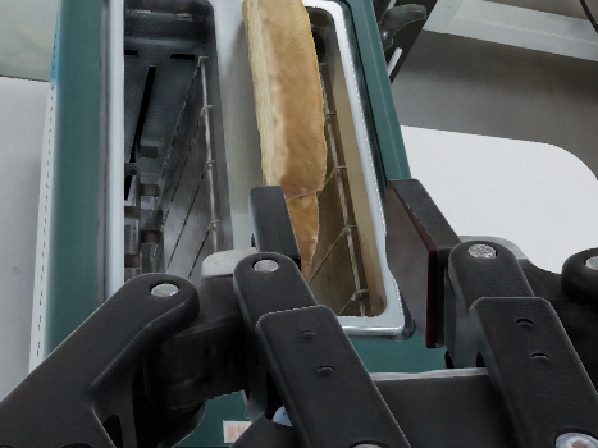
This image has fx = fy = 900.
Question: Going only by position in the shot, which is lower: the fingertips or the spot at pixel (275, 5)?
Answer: the fingertips

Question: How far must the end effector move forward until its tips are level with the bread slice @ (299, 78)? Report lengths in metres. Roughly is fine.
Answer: 0.07

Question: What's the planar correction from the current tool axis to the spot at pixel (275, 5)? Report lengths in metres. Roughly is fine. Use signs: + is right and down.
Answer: (-0.01, -0.03)

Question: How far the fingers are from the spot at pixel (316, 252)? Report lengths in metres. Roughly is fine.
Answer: 0.16

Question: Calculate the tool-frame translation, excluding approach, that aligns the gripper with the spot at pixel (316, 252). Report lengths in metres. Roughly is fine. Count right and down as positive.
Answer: (0.02, 0.08)

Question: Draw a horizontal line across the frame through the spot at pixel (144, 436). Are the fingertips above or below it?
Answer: above

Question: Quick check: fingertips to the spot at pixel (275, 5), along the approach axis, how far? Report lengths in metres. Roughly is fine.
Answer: 0.09

